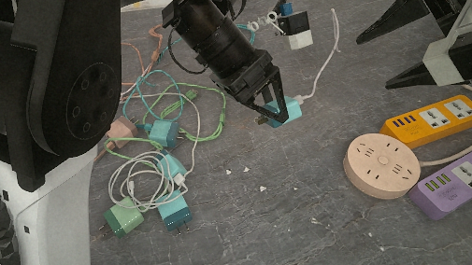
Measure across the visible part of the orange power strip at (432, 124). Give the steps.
Actual size ~ 5.5 cm
Edges: (426, 106), (437, 138)
Apparent size = sqrt((437 - 426)**2 + (138 - 106)**2) = 34 px
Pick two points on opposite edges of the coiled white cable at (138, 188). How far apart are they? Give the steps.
Actual size ~ 9.4 cm
Edges: (116, 204), (169, 168)
Apparent size = sqrt((169 - 116)**2 + (204 - 168)**2) = 64 px
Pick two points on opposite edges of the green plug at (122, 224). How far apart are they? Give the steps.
Actual size ~ 4.2 cm
Edges: (121, 237), (125, 208)
Apparent size = sqrt((125 - 121)**2 + (237 - 208)**2) = 29 px
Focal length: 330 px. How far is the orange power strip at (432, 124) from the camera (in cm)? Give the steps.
Depth = focal length * actual size / apparent size = 330 * 5.5 / 34 = 53.4 cm
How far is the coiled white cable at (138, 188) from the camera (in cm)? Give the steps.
Depth = focal length * actual size / apparent size = 330 * 9.4 / 64 = 48.5 cm
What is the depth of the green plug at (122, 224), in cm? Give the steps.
Depth = focal length * actual size / apparent size = 330 * 4.2 / 29 = 47.8 cm
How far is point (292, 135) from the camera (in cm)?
57.2
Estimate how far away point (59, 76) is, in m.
0.148
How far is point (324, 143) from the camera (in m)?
0.557
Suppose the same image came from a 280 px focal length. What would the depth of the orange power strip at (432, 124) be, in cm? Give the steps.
Depth = focal length * actual size / apparent size = 280 * 5.5 / 34 = 45.3 cm
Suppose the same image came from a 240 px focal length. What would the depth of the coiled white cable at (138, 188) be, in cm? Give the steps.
Depth = focal length * actual size / apparent size = 240 * 9.4 / 64 = 35.2 cm
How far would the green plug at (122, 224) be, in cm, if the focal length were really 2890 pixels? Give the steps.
Depth = focal length * actual size / apparent size = 2890 * 4.2 / 29 = 418.6 cm
